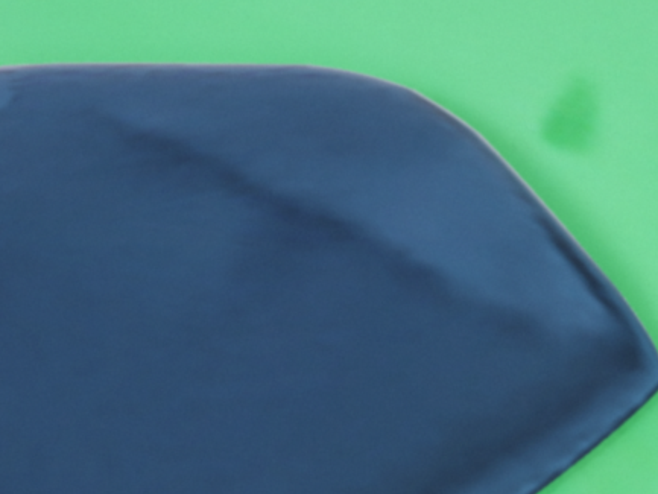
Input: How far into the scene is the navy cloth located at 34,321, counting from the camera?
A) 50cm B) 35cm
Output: B
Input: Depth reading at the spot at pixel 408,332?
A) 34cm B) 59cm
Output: A
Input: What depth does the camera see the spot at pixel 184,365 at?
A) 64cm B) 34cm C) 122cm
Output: B
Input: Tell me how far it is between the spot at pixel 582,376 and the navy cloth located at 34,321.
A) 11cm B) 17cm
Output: A
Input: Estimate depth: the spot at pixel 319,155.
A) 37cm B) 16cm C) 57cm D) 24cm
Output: A
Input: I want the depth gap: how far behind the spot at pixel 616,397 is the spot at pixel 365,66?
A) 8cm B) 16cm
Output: A
